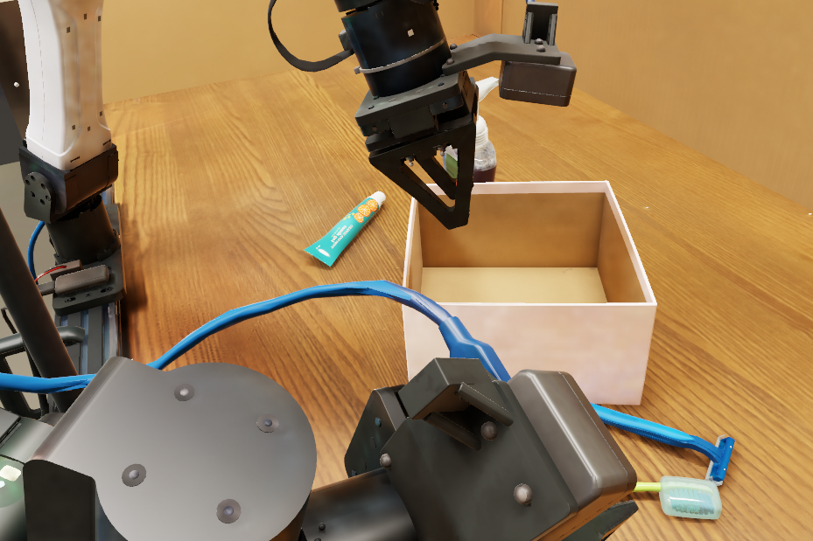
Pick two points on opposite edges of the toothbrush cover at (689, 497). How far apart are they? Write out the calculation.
True size ≈ 2.5 cm
Edges: (688, 517), (692, 478)
Apparent size = √((692 - 688)² + (517 - 478)²) = 39 px
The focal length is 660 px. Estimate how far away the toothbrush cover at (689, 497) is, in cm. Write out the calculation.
Distance from the camera = focal length × true size / apparent size = 660 × 2.5 / 39 = 42.3 cm
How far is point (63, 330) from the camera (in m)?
0.620
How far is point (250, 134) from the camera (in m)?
1.055
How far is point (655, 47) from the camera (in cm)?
91.1
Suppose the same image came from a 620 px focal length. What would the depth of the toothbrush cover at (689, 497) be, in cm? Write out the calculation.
Distance from the camera = focal length × true size / apparent size = 620 × 2.5 / 39 = 39.7 cm
